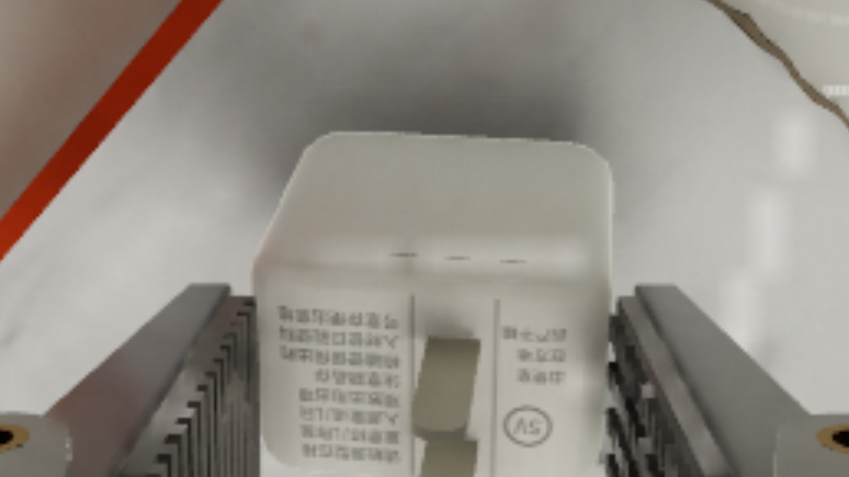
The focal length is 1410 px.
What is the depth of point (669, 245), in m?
0.195
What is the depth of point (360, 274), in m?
0.147
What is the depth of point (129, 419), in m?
0.109
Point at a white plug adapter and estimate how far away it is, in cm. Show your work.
Pixel: (432, 251)
Opposite edges: (256, 332), (608, 350)
Size in the image = √((608 − 256)² + (350 − 332)²) = 352 px
Physical size ≈ 3.7 cm
Depth = focal length × physical size / size in the image = 1410 × 3.7 / 352 = 14.8 cm
